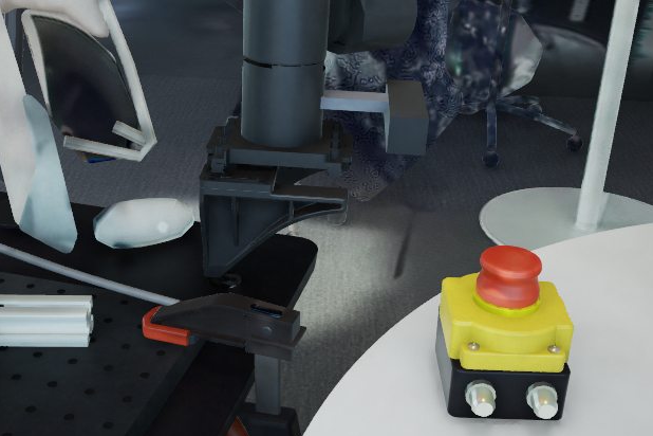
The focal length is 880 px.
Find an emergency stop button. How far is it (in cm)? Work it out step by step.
Pixel: (496, 377)
Edge pixels: (501, 419), (507, 245)
Size in the image = √((507 − 501)² + (419 − 245)²) = 174 px
Actual size ≈ 10.5 cm
Distance from the camera = focal length × actual size / size in the image = 880 × 10.5 / 174 = 53.1 cm
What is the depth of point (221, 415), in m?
0.532
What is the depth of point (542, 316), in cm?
52.3
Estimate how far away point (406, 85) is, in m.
0.632
